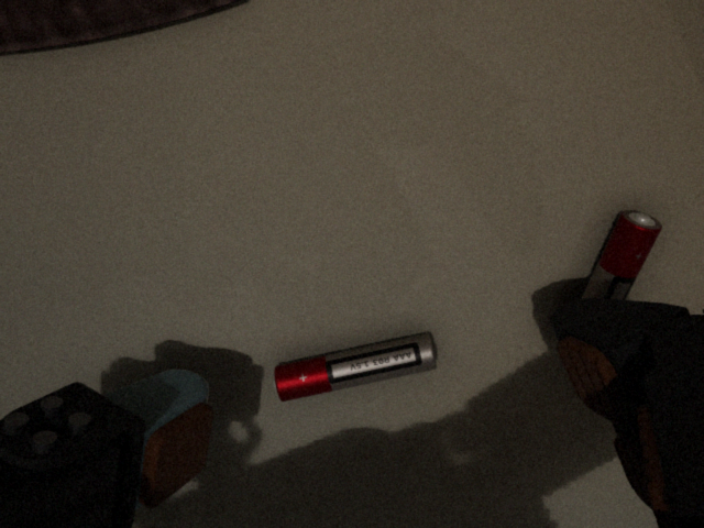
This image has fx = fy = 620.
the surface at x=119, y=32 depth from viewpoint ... 11.8 cm
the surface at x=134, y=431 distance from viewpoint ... 11.9 cm
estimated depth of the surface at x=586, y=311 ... 12.7 cm
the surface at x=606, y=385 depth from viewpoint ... 11.4 cm
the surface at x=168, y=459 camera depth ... 12.6 cm
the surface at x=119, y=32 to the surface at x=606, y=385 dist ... 11.4 cm
